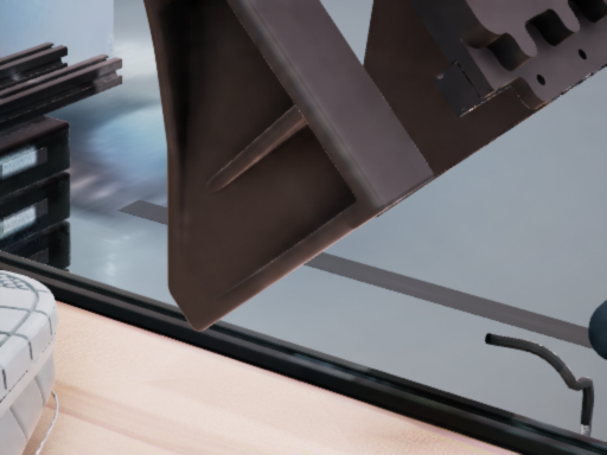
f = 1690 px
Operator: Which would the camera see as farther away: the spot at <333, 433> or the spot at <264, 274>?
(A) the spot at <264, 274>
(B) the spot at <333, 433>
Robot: B
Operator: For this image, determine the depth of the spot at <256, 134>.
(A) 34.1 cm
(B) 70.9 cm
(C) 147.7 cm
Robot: A
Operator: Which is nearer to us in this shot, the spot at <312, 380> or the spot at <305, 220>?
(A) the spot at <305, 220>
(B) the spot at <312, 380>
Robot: A
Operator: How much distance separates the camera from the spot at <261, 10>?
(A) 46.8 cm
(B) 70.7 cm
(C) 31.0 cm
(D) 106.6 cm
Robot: C
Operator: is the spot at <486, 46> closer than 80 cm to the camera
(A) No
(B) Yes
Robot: B
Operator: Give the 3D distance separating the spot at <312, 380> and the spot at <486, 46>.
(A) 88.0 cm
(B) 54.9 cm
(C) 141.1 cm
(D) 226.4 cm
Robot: B
